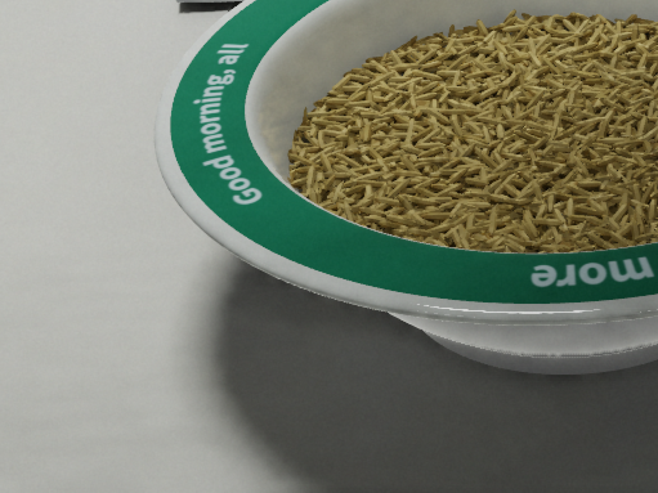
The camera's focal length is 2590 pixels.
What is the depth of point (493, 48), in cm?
57.4
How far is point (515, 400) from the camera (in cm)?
51.4
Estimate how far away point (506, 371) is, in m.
0.523
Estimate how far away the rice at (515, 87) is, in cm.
59.0
